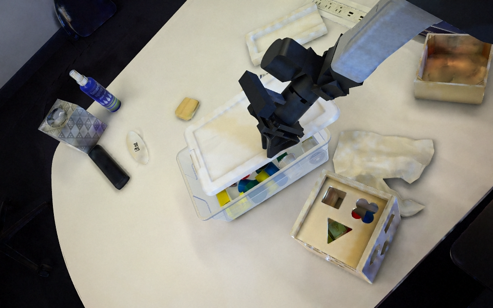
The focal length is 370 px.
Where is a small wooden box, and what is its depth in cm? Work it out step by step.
Location: (440, 77)
Edges: (449, 101), (456, 33)
Apparent size = √((456 − 449)² + (101 − 33)²) = 68 px
Real size ≈ 14.7 cm
Depth = focal length × real size / apparent size = 370 × 14.7 / 68 = 80.0 cm
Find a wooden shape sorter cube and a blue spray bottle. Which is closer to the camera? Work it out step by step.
Wooden shape sorter cube: at (357, 251), depth ≈ 62.2 cm
Blue spray bottle: at (94, 85), depth ≈ 114.4 cm
Compare the depths: 62.2 < 114.4
Closer to the camera: wooden shape sorter cube
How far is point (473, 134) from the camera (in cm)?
75.7
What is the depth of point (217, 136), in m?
0.856
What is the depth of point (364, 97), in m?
0.893
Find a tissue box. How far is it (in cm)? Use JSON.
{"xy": [79, 125], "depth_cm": 114.5}
